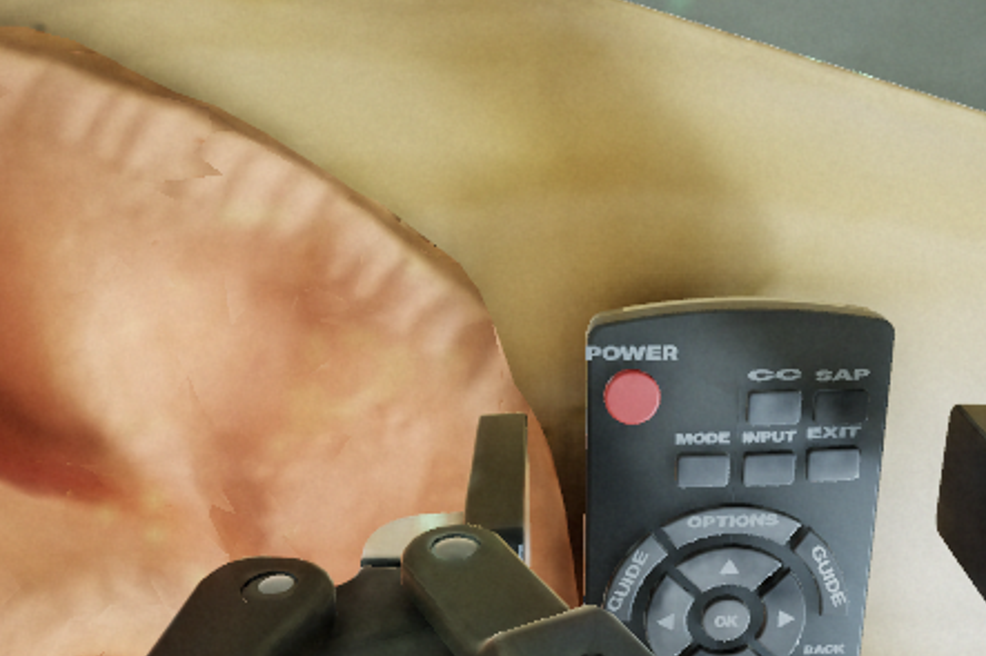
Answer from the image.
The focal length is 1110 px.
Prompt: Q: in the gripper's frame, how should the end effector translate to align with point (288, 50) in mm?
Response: Left: 68 mm, up: 59 mm.

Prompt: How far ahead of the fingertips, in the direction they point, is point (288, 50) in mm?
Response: 26 mm.

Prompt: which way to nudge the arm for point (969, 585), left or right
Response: Right.

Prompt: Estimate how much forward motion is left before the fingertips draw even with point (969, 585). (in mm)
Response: 26 mm.

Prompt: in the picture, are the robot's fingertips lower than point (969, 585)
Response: No.

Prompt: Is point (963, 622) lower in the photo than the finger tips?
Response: Yes.

